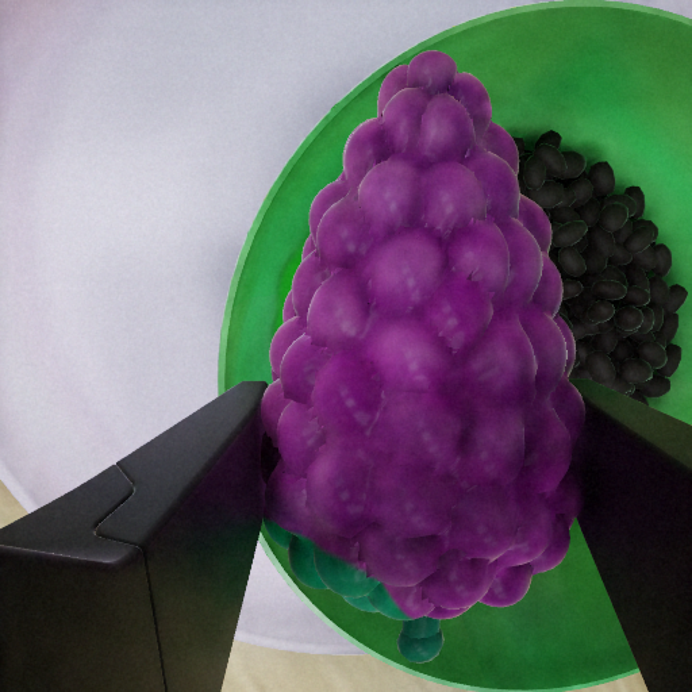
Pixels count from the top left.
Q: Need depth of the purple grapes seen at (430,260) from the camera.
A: 8.4 cm
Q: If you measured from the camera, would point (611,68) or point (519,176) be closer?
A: Point (611,68)
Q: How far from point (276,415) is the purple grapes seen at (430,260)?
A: 2.9 cm
